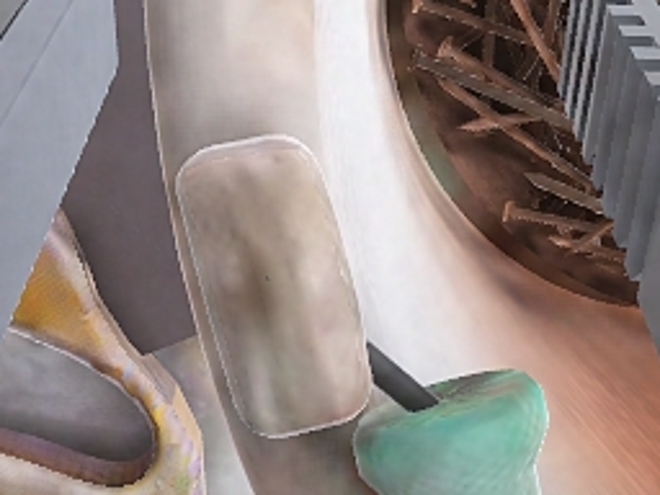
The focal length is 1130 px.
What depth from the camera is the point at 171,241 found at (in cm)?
30.5

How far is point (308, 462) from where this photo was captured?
112 mm

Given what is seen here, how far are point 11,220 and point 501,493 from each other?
0.053 metres

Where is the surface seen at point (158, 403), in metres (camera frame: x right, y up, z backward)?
(-0.046, -0.042, -0.304)

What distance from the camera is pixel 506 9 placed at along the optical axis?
0.900 feet

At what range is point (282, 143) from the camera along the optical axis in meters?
0.098

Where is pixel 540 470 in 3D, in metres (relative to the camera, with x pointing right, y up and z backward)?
(0.036, -0.038, -0.193)

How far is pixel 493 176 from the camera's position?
0.286m

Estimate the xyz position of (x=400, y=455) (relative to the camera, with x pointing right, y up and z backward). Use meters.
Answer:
(0.006, -0.018, -0.099)

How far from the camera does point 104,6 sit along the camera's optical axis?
0.093m

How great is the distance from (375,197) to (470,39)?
0.460ft

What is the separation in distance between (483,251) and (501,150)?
0.028 m

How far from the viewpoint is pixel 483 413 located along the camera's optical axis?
0.098m

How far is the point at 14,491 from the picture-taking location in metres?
0.301

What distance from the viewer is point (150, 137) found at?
0.299 meters
